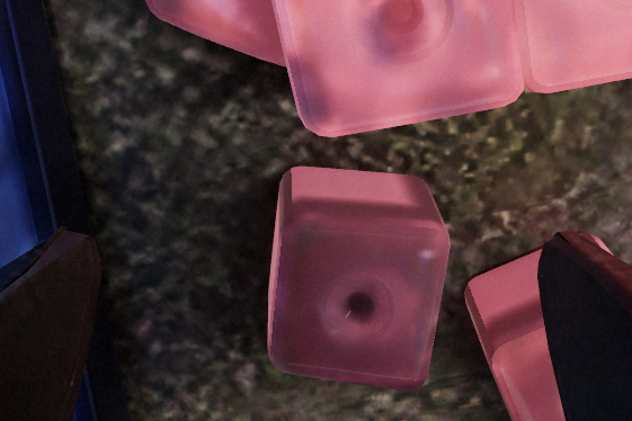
> The pink cube at column 359, row 306 — how far ahead of the fingertips along the approach axis?
Around 5.8 centimeters
> How far forward is the surface at column 273, row 202, measured from the fingertips along where the gripper points?
Around 10.8 centimeters
> How far do I need to slide sideways to line up with the surface at column 273, row 202?
Left by 1.9 centimeters
> Sideways distance, fingertips to the pink cube at column 359, row 306?
Right by 1.1 centimeters
